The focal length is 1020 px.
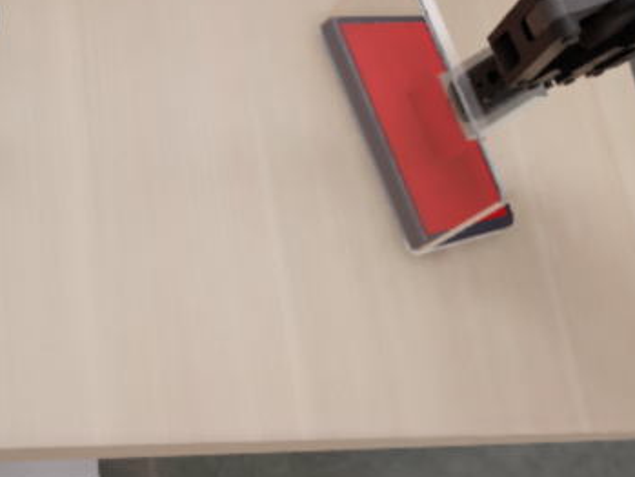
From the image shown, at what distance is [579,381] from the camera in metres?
0.54

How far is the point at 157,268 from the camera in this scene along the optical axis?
0.39 m

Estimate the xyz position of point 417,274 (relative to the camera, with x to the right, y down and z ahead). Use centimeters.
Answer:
(4.8, 1.7, 48.8)

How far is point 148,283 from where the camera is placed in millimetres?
388

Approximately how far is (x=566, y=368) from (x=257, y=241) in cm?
19.9

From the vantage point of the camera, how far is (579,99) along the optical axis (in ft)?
2.13

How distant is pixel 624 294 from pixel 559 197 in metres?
0.07

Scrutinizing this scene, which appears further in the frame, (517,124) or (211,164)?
(517,124)

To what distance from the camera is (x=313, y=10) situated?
1.680 feet

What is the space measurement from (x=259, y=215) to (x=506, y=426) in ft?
0.53

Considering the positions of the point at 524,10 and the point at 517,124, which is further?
the point at 517,124

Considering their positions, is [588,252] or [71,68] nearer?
[71,68]

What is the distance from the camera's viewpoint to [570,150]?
0.62 m

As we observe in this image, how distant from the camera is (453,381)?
0.48 meters

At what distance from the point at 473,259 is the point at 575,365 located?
83 millimetres

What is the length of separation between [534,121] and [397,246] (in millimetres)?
166

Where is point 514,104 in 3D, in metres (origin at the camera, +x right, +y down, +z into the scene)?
(0.092, -0.063, 0.480)

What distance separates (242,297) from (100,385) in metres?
0.08

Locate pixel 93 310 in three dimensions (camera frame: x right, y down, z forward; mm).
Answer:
(-81, 26, 368)

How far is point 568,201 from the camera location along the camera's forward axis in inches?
23.48

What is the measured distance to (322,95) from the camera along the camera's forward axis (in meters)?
0.49

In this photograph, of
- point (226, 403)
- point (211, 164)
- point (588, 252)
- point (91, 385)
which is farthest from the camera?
point (588, 252)

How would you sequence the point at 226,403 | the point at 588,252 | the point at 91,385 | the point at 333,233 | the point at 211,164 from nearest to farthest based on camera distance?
the point at 91,385 → the point at 226,403 → the point at 211,164 → the point at 333,233 → the point at 588,252
